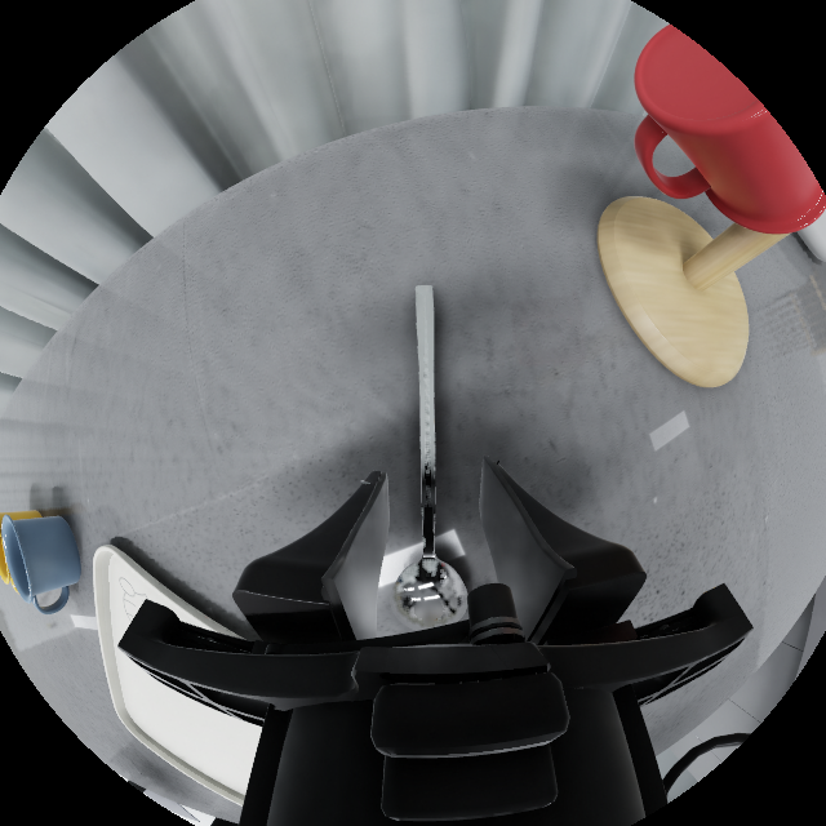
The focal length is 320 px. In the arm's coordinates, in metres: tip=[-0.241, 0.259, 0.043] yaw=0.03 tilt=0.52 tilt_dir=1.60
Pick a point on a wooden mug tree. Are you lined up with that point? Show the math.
Wooden mug tree: pixel (658, 261)
Going straight down, the gripper lands at: (432, 479)
Error right in the image ≈ 0.153 m
Error up in the image ≈ 0.124 m
Image right, in the arm's axes = (cos(yaw), sin(yaw)) = (cos(0.03), sin(0.03)) = (1.000, 0.030)
Image up, in the arm's axes = (-sin(yaw), cos(yaw)) = (-0.030, 1.000)
Move = error right × image right + error up × image up = 0.153 × (1.000, 0.030) + 0.124 × (-0.030, 1.000) = (0.149, 0.129) m
Goal = tip + move = (-0.241, 0.259) + (0.149, 0.129) = (-0.092, 0.388) m
Length of the move = √(0.149² + 0.129²) = 0.197 m
Lined up (within 0.02 m)? 0.197 ≥ 0.02, so no
